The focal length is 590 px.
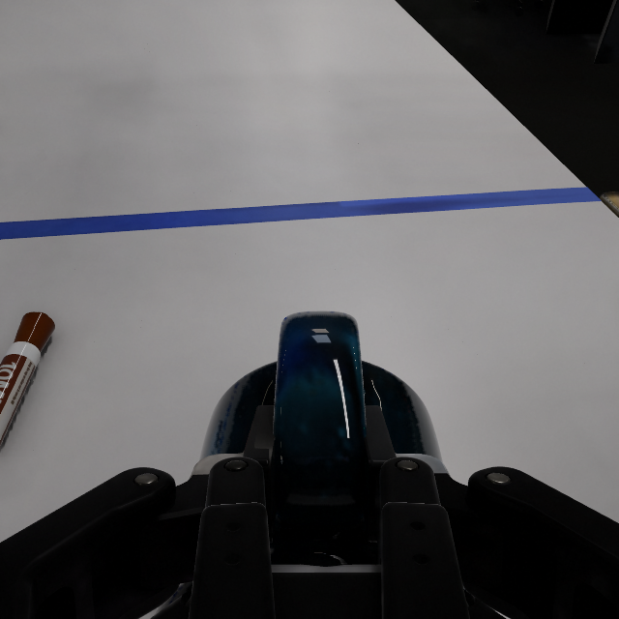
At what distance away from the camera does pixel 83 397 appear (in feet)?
1.058

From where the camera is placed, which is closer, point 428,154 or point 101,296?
point 101,296

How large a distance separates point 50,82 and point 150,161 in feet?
0.767

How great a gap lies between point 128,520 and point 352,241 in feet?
1.141

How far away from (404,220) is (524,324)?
0.136 meters

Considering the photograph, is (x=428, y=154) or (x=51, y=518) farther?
(x=428, y=154)

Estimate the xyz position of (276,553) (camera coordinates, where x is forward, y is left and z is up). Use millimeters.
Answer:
(152, 9, -63)

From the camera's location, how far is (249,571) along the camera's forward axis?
88 millimetres

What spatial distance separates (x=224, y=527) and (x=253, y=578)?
1.5 cm

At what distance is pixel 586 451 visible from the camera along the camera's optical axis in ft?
1.000

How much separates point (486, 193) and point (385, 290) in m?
0.166

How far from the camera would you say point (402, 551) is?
0.304 feet

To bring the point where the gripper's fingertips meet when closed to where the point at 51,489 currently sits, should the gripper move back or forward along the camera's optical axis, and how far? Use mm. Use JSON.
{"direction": "forward", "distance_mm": 104}

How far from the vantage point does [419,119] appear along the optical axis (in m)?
0.613

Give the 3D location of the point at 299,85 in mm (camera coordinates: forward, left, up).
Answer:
(675, 12, 258)

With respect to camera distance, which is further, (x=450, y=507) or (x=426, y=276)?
(x=426, y=276)

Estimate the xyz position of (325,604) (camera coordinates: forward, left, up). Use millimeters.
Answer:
(90, -2, -45)

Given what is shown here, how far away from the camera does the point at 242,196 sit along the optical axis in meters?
0.487

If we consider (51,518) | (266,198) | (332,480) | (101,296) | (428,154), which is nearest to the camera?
(51,518)

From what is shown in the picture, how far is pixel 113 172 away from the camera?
511 mm

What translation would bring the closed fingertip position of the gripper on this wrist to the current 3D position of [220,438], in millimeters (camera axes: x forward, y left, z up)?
(31, 34, -7)

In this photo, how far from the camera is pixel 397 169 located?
52.9 cm

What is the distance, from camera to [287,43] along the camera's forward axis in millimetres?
788

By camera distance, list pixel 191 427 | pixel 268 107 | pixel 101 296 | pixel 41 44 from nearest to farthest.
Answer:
pixel 191 427, pixel 101 296, pixel 268 107, pixel 41 44

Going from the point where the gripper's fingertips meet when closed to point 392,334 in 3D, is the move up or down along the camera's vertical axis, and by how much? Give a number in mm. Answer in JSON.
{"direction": "up", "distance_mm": 23}

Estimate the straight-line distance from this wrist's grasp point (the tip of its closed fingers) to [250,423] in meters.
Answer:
0.034
